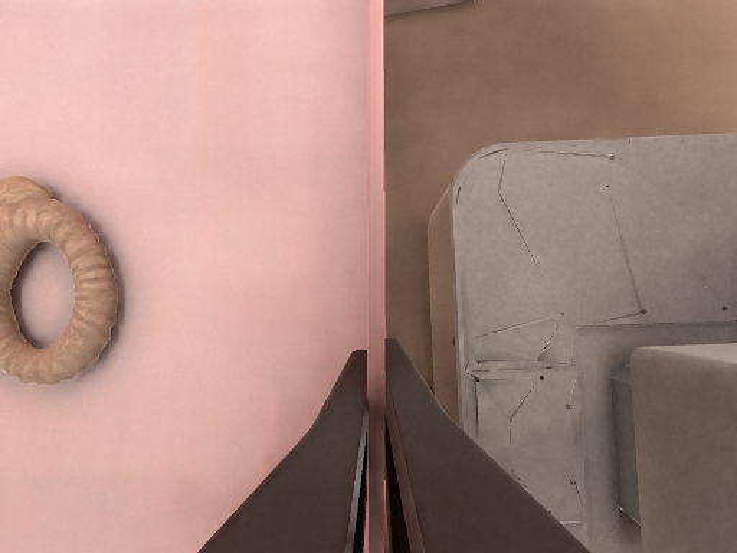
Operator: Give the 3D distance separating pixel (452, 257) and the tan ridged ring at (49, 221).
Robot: About 30.1 cm.
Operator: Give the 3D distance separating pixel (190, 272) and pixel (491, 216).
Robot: About 28.4 cm.
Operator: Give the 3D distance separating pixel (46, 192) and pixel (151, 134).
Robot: About 4.6 cm.
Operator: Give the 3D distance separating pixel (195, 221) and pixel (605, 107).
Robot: About 64.8 cm.
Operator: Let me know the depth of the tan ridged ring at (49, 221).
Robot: Roughly 19.3 cm.
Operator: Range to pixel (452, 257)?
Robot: The camera is 42.6 cm from pixel (452, 257).
